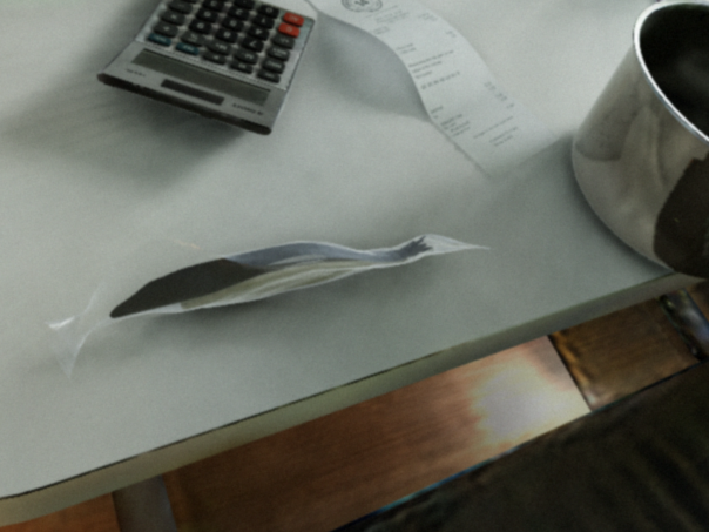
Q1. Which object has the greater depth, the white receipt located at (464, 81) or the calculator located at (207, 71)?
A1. The white receipt.

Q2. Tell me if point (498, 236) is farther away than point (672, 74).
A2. Nope.

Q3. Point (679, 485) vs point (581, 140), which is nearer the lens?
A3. Point (581, 140).

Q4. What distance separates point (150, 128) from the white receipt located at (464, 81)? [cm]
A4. ~22.8 cm.

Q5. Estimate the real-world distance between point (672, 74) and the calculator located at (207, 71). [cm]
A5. ~33.7 cm.

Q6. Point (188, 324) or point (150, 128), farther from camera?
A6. Point (150, 128).

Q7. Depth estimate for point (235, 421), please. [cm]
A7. ~35.0 cm.

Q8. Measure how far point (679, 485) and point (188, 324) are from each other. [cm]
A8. ~47.7 cm.

